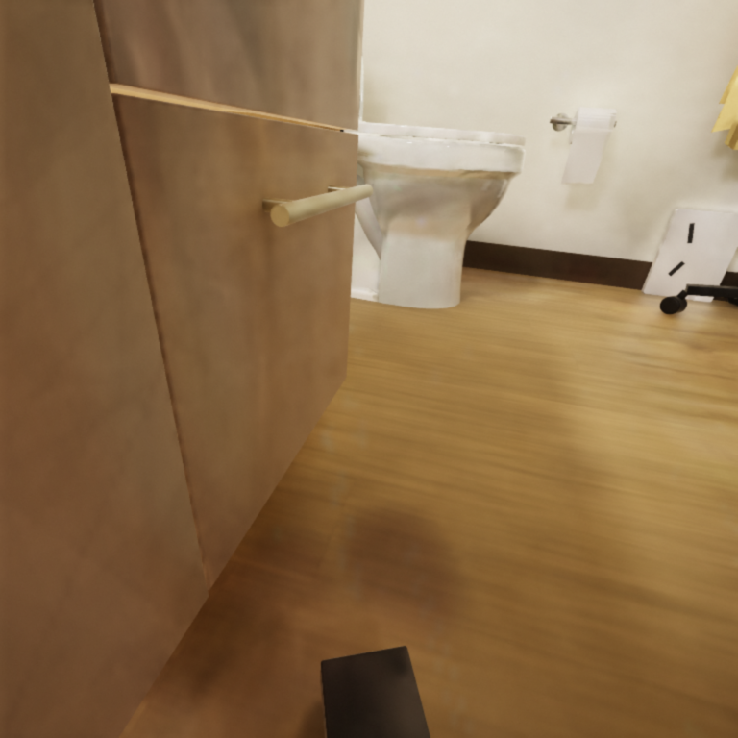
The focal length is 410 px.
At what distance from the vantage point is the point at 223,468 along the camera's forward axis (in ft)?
0.909

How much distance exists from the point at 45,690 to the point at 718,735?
0.452 m

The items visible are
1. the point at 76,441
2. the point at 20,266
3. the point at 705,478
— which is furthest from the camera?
the point at 705,478

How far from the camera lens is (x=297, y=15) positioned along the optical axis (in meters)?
0.264

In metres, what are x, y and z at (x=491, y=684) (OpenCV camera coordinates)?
(0.100, 0.258, 0.334)

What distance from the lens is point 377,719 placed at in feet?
0.858

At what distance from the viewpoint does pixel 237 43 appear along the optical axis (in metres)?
0.211

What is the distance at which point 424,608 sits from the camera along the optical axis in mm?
386

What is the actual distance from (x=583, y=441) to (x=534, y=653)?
14.28 inches

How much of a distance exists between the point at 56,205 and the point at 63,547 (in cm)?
12.8

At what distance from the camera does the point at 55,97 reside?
0.128m

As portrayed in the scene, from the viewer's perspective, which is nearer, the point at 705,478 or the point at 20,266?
the point at 20,266

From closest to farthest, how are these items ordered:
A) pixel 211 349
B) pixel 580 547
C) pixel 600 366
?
1. pixel 211 349
2. pixel 580 547
3. pixel 600 366

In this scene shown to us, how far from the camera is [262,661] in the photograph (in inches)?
13.27

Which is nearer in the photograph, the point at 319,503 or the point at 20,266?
the point at 20,266

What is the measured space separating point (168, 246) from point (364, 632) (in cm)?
35.0

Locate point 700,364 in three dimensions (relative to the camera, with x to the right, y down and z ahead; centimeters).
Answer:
(74.5, -1.0, 92.1)

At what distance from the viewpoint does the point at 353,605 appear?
1.257 ft

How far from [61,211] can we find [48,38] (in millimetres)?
49

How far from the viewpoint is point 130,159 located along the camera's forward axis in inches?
6.31

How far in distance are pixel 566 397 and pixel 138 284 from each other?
743 mm

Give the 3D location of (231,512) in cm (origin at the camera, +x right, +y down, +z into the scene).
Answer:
(-10.1, 10.5, 30.0)

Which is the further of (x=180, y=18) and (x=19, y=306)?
(x=180, y=18)
